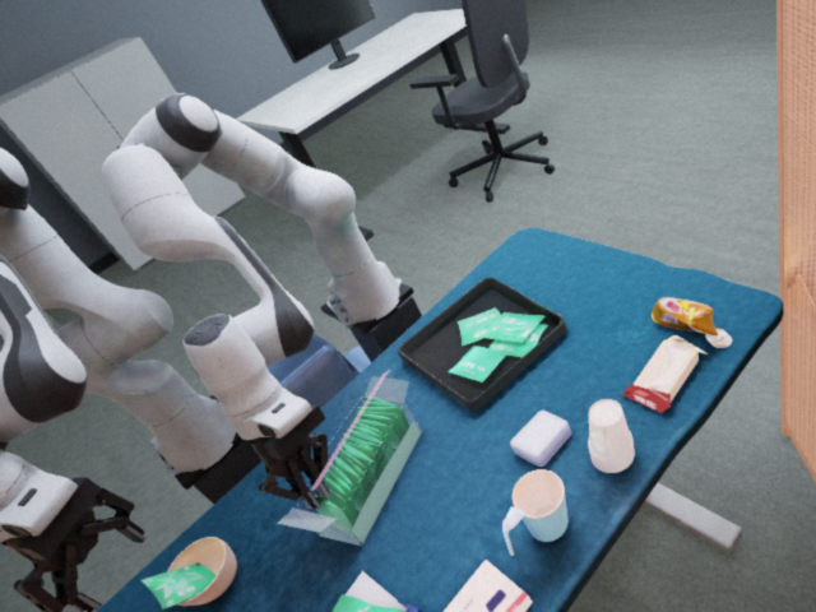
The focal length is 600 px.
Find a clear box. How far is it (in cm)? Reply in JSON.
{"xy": [366, 497], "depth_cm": 101.6}
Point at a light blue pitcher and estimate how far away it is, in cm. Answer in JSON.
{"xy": [528, 499], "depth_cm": 92.5}
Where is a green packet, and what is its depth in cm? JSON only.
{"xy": [182, 588], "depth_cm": 99.3}
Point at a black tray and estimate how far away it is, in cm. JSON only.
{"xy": [443, 333], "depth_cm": 136.2}
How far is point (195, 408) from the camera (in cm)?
122.9
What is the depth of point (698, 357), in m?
1.073
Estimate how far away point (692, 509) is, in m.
1.606
